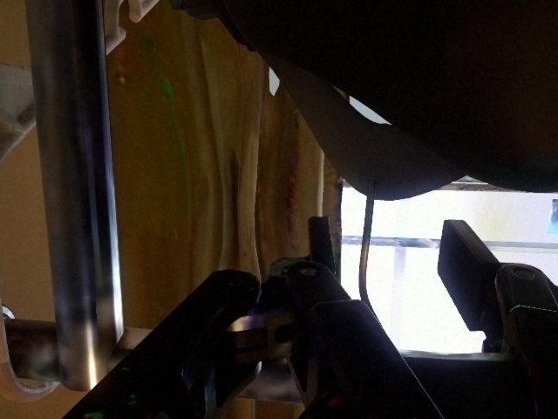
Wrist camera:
**Question:** Which is at a greater distance from the camera, pixel [307, 127] or pixel [75, 308]?
**Answer:** pixel [307, 127]

**Question:** Estimate how far from the lens pixel [312, 1] is.
**Answer:** 10.9 cm

**Question:** How far away from the viewer does pixel [132, 353] sit?
**Answer:** 9.1 cm

**Question:** How far from the camera would you say pixel [117, 278] is?
**Answer:** 17.4 cm

